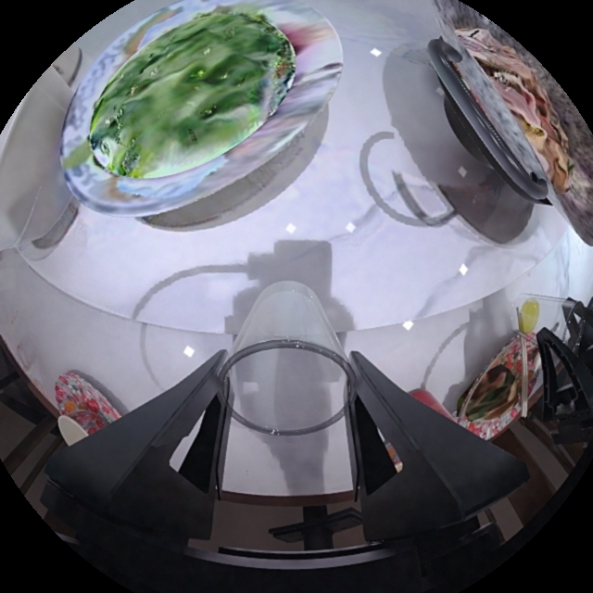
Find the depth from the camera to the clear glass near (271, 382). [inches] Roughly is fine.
5 in
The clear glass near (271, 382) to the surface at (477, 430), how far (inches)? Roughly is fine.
16 in
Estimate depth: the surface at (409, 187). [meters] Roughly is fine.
0.17 m
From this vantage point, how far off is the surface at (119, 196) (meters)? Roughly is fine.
0.11 m
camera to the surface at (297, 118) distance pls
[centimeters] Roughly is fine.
10 cm
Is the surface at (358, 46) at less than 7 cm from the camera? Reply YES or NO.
NO
